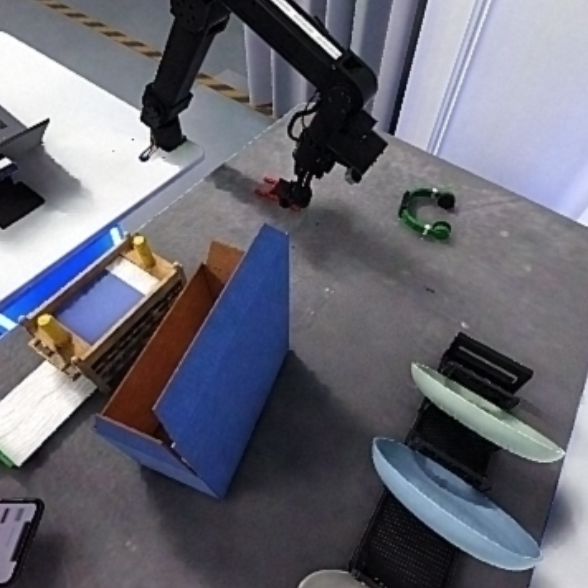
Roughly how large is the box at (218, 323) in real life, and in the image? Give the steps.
Physical span ~ 27.4 cm
Edges: (153, 469), (264, 223)
Span in pixels = sqrt((264 - 153)**2 + (469 - 223)**2) = 270 px
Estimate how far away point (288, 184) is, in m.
0.695
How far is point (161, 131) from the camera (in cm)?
85.4
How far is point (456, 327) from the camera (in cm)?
70.5
